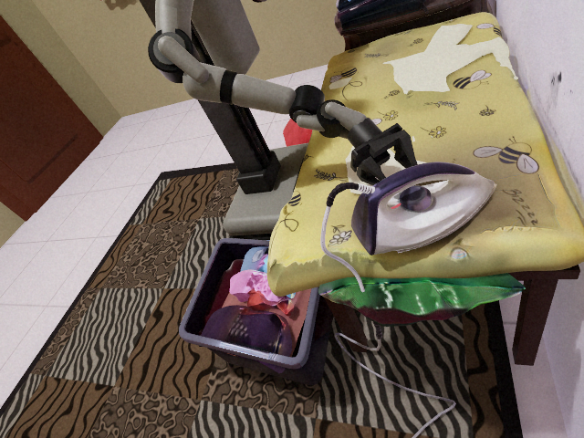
Query: Need the farther of the laundry basket at (x=306, y=357) and pixel (x=225, y=372) from the camera.
Result: Pixel (x=225, y=372)
Query: Estimate how far from the lens pixel (x=372, y=141) is.
Result: Approx. 63.1 centimetres
Query: Tell me the distance from the viewpoint to pixel (x=249, y=153).
Result: Approx. 129.9 centimetres
